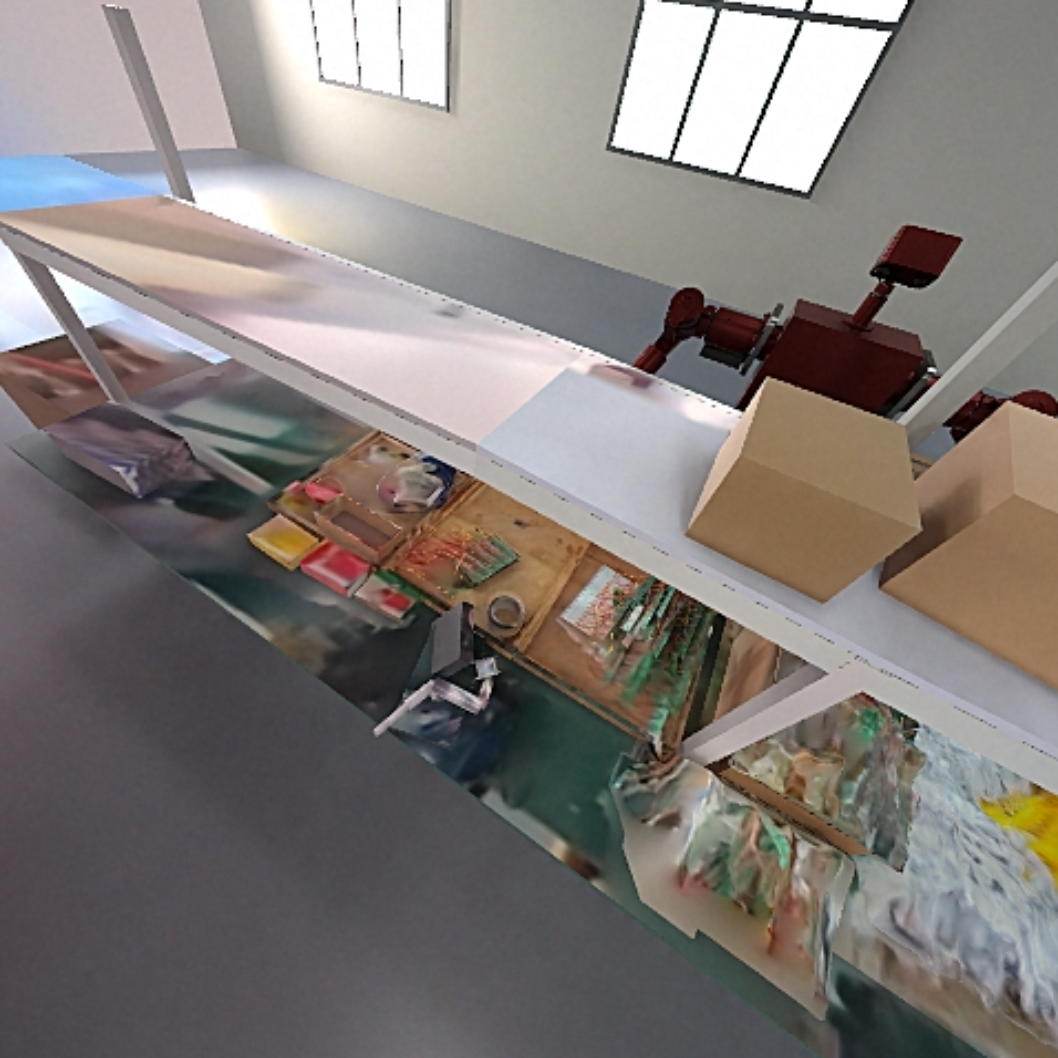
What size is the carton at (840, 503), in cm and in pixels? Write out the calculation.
True span: about 25.8 cm
Opposite edges: (721, 446), (911, 537)
Span in the image = sqrt((911 - 721)^2 + (537 - 446)^2) = 211 px
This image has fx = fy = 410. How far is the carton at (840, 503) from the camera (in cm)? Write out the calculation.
Depth = focal length * true span / span in the image = 410 * 25.8 / 211 = 50.1 cm
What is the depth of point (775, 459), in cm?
47.0
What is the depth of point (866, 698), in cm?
81.3
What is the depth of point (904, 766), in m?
0.776
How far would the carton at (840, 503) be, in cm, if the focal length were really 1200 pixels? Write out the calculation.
Depth = focal length * true span / span in the image = 1200 * 25.8 / 211 = 146.7 cm
